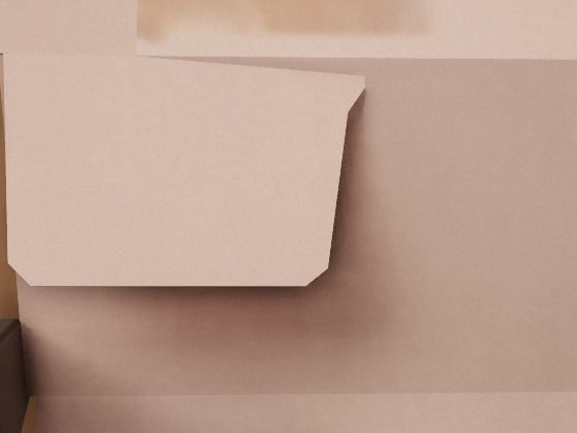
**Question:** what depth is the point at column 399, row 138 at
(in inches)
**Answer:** 4 in.

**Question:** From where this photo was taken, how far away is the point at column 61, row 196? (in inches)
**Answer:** 4 in.

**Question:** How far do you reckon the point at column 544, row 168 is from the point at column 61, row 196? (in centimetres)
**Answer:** 6 cm.

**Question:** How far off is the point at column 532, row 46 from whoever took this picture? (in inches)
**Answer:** 4 in.

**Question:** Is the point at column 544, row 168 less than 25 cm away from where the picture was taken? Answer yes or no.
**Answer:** Yes.

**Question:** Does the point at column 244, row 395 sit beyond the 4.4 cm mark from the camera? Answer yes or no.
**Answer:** Yes.

